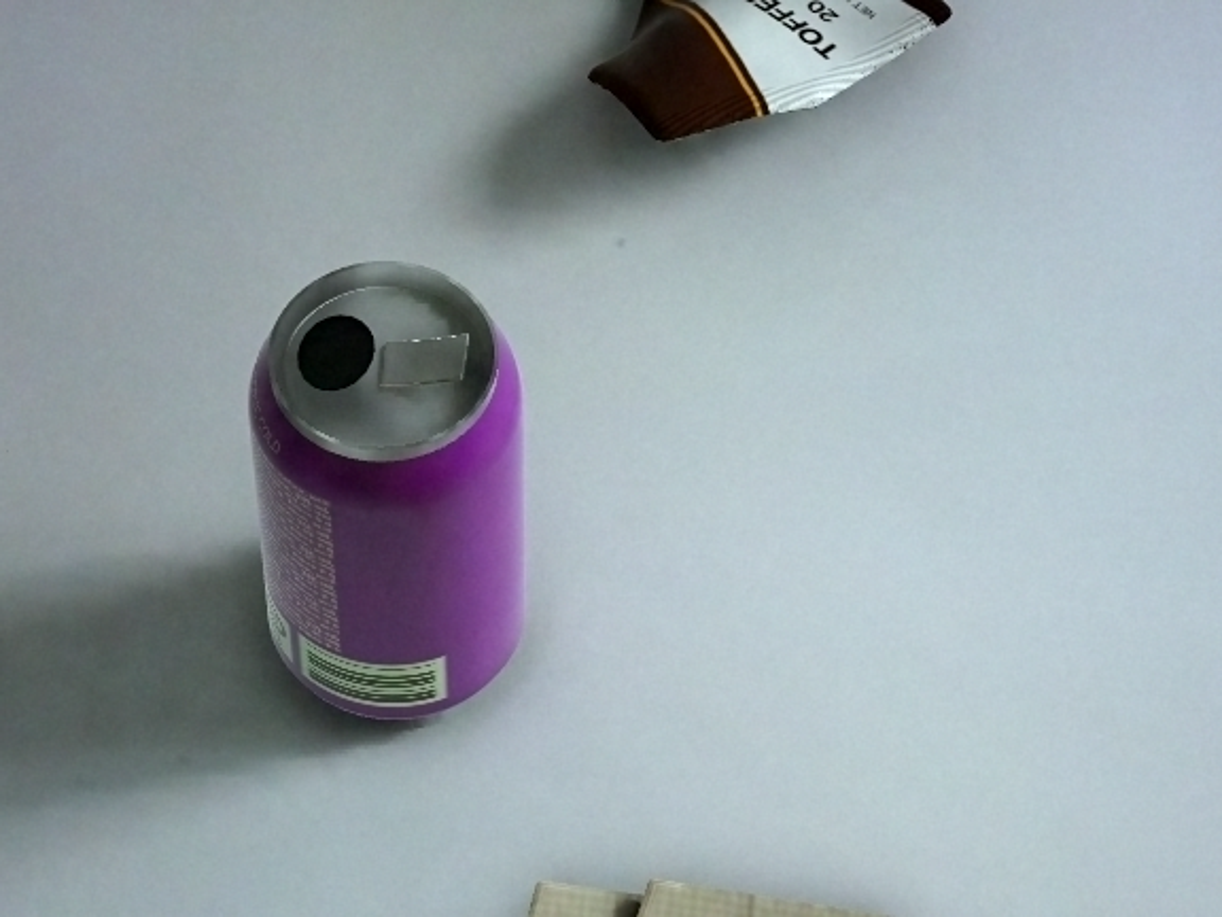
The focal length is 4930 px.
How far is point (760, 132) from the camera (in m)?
1.36
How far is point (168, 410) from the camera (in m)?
1.30
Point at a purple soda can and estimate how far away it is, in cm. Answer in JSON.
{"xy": [423, 623], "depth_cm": 120.7}
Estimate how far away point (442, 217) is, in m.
1.34
